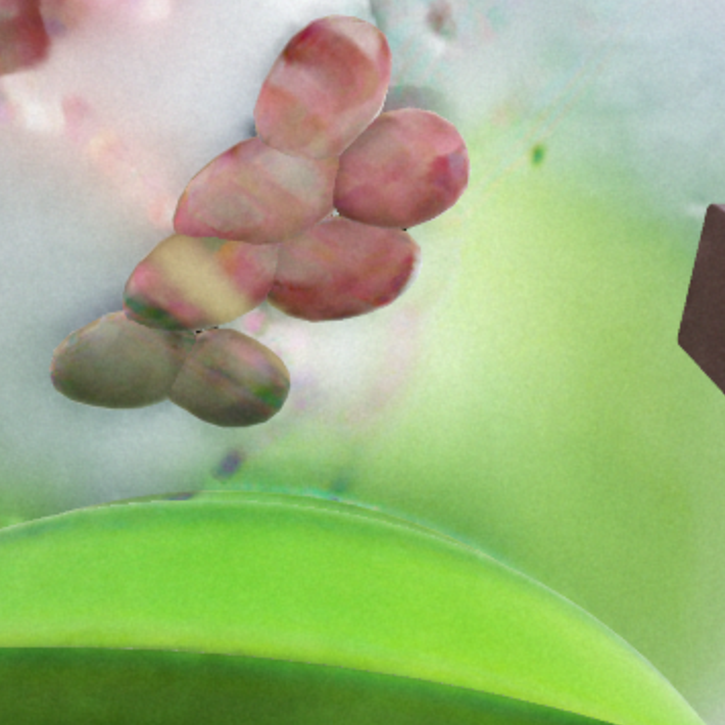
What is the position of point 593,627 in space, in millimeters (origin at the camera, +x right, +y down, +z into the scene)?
(54, 62, 183)

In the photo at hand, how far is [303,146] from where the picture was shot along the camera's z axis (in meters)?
0.16

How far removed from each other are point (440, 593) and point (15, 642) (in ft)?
0.26

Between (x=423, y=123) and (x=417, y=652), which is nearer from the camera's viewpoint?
(x=417, y=652)

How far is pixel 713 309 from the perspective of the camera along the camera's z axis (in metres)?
0.09

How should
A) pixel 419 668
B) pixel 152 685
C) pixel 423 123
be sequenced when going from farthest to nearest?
pixel 423 123
pixel 419 668
pixel 152 685

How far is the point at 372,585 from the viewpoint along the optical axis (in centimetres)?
15.2

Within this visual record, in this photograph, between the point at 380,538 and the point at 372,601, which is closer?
the point at 372,601

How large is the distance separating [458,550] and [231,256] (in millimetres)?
86

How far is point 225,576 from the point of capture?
5.72 inches

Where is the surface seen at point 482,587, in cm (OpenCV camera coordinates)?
(2.6, 4.8, 16.8)

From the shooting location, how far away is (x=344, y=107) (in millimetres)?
155

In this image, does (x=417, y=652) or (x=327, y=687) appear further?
(x=417, y=652)

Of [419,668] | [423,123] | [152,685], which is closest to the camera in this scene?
[152,685]

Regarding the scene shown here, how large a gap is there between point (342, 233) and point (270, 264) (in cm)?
1.7

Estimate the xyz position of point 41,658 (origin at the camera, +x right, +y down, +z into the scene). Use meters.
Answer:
(-0.037, 0.034, 0.089)

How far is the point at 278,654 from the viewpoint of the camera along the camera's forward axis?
0.12m

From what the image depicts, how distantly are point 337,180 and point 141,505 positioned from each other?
0.09 m

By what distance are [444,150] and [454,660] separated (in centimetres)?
9.9

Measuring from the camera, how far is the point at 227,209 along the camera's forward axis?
0.536 feet

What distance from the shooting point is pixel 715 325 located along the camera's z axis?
3.69 inches

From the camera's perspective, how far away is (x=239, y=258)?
0.17 m
